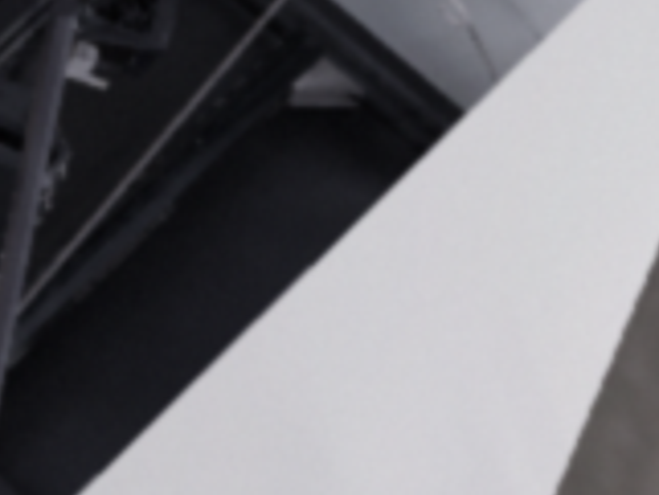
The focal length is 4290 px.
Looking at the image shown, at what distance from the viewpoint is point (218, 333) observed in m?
2.293

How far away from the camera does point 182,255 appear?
2310mm

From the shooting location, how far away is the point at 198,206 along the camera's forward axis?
7.627 feet

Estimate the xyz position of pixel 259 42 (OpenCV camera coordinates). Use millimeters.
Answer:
(-39, -113, 2376)

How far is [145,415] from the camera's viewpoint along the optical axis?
2.265 metres

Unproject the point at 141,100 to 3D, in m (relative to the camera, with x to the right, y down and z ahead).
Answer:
(-0.103, -0.081, 2.348)

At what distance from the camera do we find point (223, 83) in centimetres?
236.1

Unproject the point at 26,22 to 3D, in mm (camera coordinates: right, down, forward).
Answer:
(-84, -62, 1182)

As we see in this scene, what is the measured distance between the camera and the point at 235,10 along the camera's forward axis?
2.383 metres

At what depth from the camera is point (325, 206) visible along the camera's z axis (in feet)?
7.670

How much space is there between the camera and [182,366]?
2281 millimetres

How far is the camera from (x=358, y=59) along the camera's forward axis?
2.358 m
